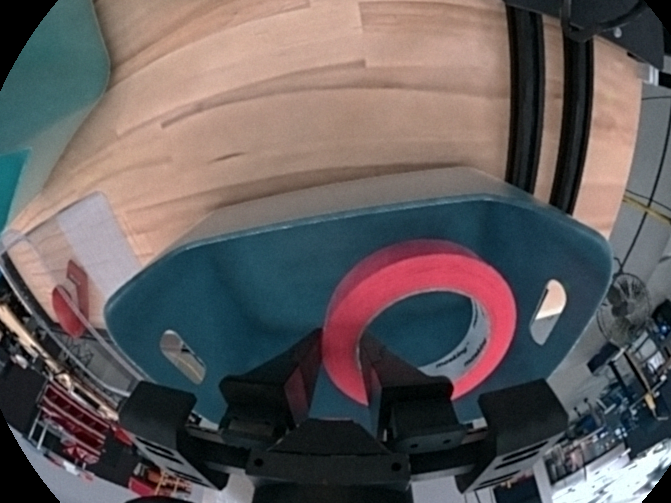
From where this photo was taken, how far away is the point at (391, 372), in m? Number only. 0.095
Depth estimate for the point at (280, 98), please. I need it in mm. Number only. 151
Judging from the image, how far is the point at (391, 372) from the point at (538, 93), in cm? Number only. 19.2
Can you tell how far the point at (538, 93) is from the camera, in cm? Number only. 11.7
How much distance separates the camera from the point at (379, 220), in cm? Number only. 20.0
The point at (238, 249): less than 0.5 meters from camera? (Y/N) Y
